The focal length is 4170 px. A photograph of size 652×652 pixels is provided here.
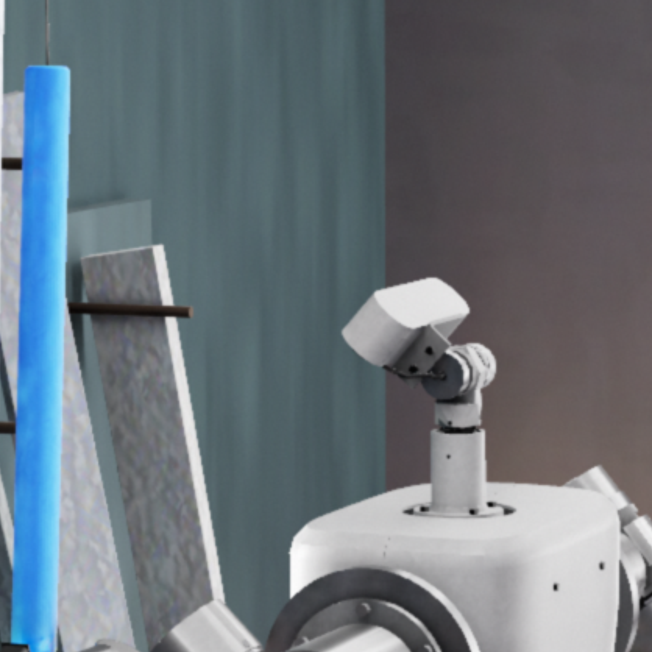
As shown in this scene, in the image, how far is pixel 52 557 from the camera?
4.081 meters

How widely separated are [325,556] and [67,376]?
5.426 ft

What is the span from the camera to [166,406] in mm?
5035

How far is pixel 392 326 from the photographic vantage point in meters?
3.238

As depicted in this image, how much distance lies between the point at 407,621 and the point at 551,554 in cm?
15.6

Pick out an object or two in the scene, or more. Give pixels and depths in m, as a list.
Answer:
- long blue rod (50,89): 4.066 m
- grey slab (163,495): 5.052 m

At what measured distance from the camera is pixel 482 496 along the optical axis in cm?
330.3

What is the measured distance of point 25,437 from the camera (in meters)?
4.075

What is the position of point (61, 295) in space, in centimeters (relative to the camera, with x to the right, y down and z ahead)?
(-25.9, -3.0, 408.1)

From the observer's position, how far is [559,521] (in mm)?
3261

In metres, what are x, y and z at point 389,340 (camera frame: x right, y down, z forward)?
(0.049, 0.012, 3.244)

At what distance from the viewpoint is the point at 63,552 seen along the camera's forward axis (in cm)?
482.9

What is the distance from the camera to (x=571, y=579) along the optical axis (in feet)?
10.715

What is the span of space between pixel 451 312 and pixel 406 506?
159 mm

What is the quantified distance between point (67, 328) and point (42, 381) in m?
0.737
